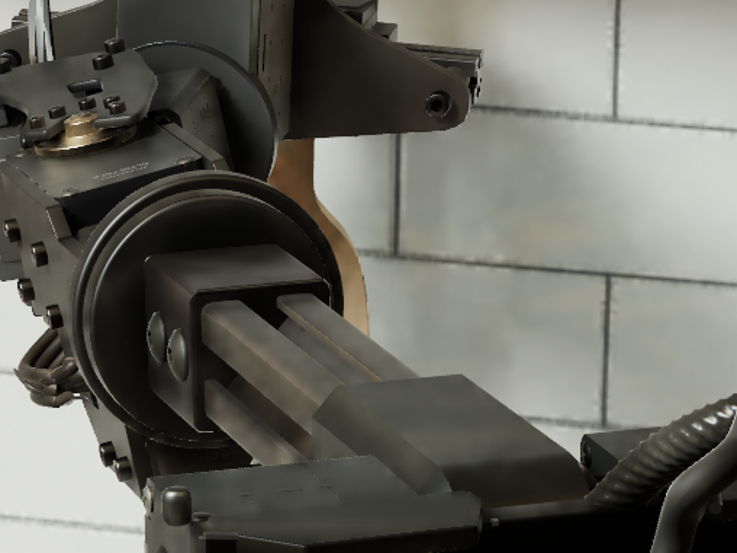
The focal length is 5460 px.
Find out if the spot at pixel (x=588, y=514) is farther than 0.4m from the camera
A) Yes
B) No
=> A)
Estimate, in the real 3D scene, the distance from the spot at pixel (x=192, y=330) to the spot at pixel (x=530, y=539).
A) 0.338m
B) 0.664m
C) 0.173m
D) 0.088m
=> C)
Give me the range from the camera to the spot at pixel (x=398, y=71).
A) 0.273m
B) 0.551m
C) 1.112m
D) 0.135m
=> C)
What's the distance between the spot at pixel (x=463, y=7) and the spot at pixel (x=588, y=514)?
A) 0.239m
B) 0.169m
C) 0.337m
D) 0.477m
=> D)
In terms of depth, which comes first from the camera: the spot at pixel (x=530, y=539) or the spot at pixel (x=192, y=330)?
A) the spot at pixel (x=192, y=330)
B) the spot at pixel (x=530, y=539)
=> B)
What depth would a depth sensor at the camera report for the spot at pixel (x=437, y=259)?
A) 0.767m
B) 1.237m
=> B)
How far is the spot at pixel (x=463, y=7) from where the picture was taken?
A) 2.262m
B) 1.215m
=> B)
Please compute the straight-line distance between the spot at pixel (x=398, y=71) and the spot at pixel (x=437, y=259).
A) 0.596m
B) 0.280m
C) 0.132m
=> C)
